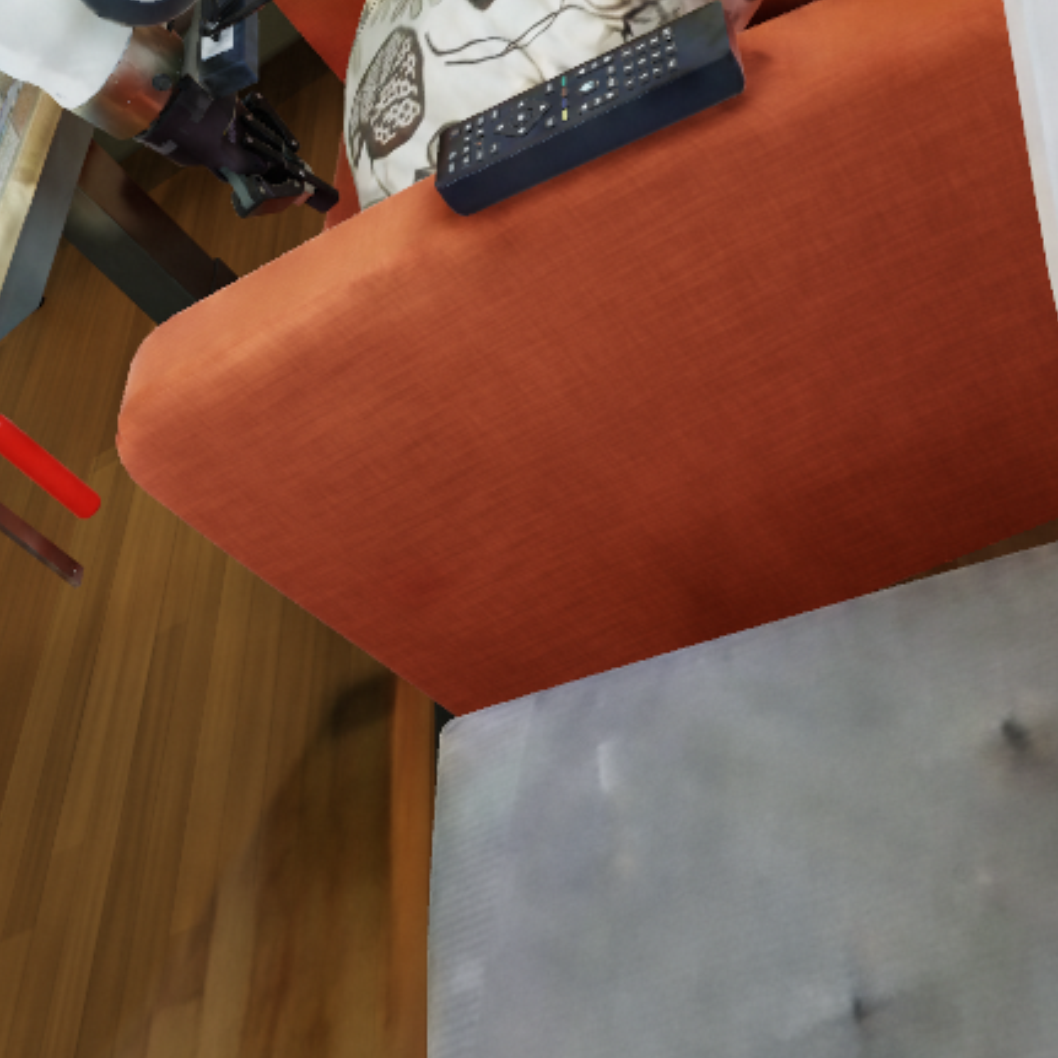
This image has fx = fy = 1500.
I need the length of the remote control.
A: 77mm
B: 53mm
C: 164mm
D: 112mm
Answer:
C
What distance is the remote control from the camera at?
A: 727mm
B: 395mm
C: 1340mm
Answer:
A
